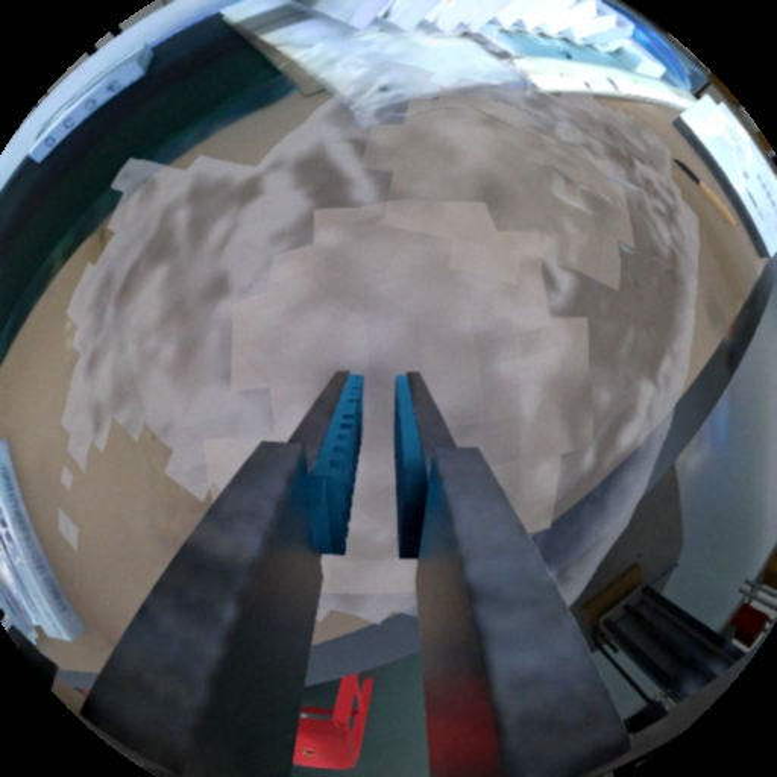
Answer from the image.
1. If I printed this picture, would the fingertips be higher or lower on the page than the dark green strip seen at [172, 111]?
The fingertips are lower in the picture.
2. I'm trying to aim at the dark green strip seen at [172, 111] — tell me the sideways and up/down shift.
20.4 centimeters left and 23.0 centimeters up in the end effector's frame.
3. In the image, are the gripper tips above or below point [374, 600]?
The gripper tips appear above point [374, 600] in the image.
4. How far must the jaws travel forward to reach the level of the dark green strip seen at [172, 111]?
16.1 centimeters from the fingertips.
